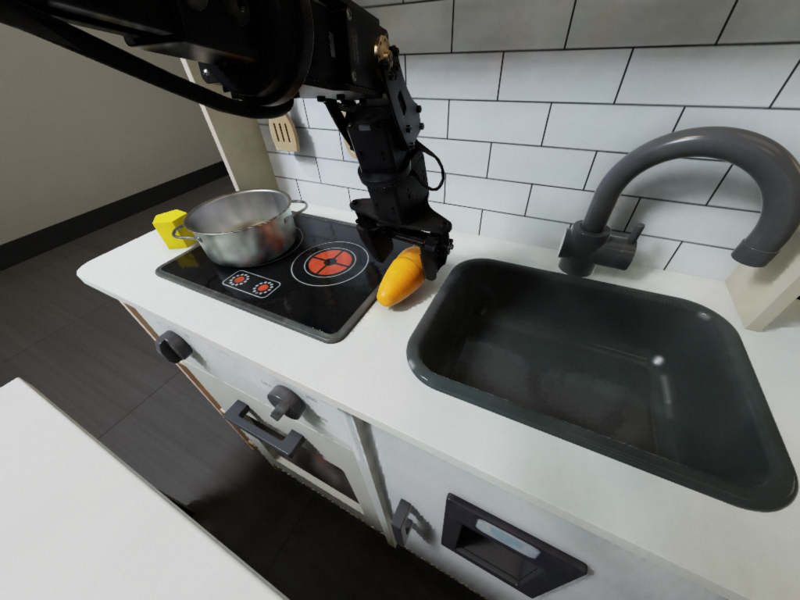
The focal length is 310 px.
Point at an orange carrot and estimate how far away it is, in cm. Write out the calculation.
Pixel: (394, 284)
Edge pixels: (378, 301), (415, 264)
Span in the image = √((415 - 378)² + (301 - 264)²) = 52 px
Physical span ≈ 5.1 cm
Depth = focal length · physical span / span in the image = 310 · 5.1 / 52 = 30.4 cm
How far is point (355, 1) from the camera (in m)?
0.30
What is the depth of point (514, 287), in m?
0.34
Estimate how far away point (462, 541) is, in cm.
36.7
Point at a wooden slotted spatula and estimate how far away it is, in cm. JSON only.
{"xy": [278, 125], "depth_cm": 40.2}
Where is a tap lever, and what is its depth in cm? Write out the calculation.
Pixel: (630, 241)
Edge pixels: (619, 270), (638, 222)
Span in the image = √((638 - 619)² + (270 - 222)²) = 52 px
Physical span ≈ 4.7 cm
Depth = focal length · physical span / span in the image = 310 · 4.7 / 52 = 28.0 cm
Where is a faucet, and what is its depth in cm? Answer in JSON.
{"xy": [780, 187], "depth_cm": 19.7}
